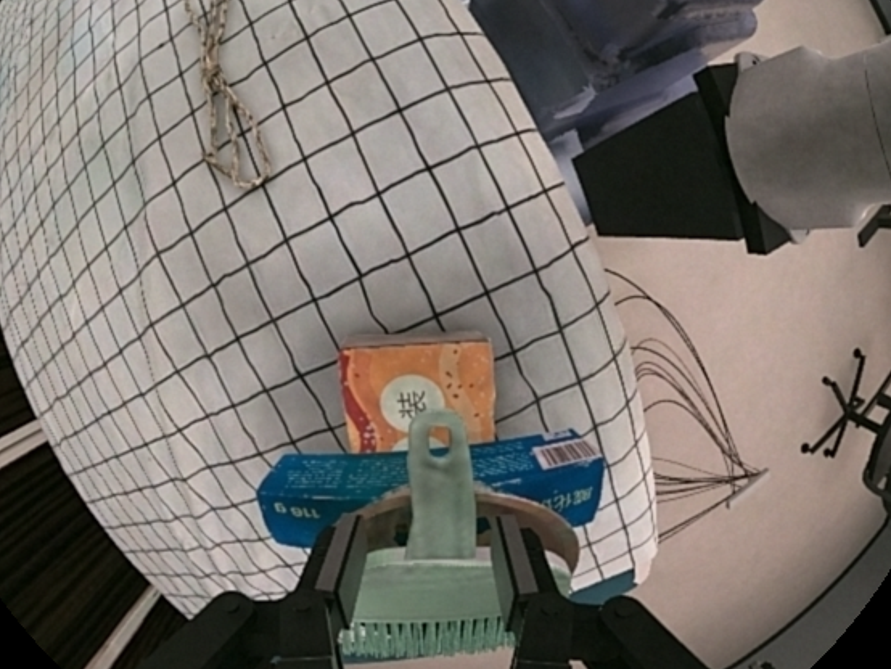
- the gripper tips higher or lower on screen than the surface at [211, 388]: lower
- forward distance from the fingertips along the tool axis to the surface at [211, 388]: 16.7 cm
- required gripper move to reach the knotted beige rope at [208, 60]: left: 18.7 cm, then up: 25.9 cm, then forward: 15.2 cm
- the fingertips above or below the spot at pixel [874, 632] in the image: above
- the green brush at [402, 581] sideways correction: left: 1.1 cm
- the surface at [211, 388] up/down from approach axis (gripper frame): down: 2.1 cm
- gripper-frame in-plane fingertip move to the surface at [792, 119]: right: 25.7 cm, then up: 19.8 cm
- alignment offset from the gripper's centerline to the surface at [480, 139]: right: 3.4 cm, then up: 17.3 cm
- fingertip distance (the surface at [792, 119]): 33.3 cm
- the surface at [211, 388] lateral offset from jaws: left: 19.3 cm
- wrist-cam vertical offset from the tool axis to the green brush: down: 3.8 cm
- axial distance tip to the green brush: 1.2 cm
